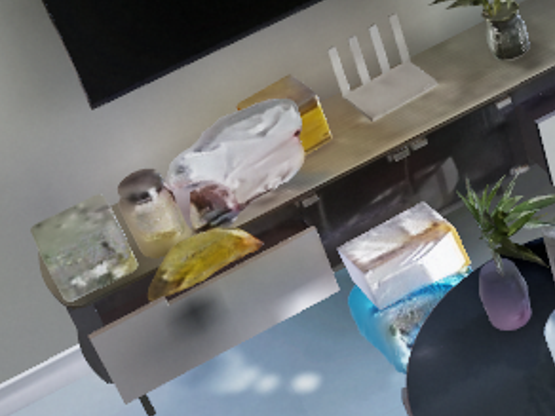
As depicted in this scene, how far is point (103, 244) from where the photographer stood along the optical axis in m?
3.220

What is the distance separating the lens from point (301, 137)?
3411mm

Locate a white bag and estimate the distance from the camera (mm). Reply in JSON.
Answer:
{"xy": [265, 151], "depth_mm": 3266}

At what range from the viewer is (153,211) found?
10.571 feet

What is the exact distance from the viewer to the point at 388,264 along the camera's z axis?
3.293 m

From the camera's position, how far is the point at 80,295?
128.63 inches

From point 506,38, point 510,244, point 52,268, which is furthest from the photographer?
point 506,38

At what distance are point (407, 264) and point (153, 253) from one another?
0.606 meters

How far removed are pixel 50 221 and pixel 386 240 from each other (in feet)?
2.631

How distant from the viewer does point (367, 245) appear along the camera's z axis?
336.4 cm

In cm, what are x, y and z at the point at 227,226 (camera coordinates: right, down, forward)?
(-11.9, 4.5, 330.1)

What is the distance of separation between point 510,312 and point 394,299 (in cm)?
65.7

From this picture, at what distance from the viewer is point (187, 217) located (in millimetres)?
3304

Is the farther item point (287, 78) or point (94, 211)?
point (287, 78)

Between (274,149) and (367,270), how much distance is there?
0.363 meters

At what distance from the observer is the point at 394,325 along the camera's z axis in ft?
10.833

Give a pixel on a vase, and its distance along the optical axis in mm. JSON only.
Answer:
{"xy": [512, 40], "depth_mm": 3453}

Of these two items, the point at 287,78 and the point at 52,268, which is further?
the point at 287,78

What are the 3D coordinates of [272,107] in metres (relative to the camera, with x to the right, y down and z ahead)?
(-0.011, -0.235, 3.231)
